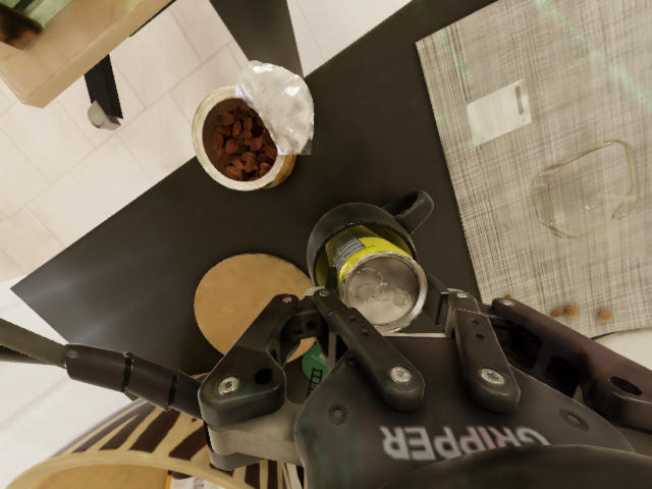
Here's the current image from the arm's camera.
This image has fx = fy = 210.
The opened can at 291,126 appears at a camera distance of 18.3 cm.
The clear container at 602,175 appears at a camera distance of 24.0 cm.
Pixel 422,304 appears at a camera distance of 13.4 cm.
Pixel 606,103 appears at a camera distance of 23.1 cm.
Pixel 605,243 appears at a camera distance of 27.5 cm.
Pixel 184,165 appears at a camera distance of 25.8 cm.
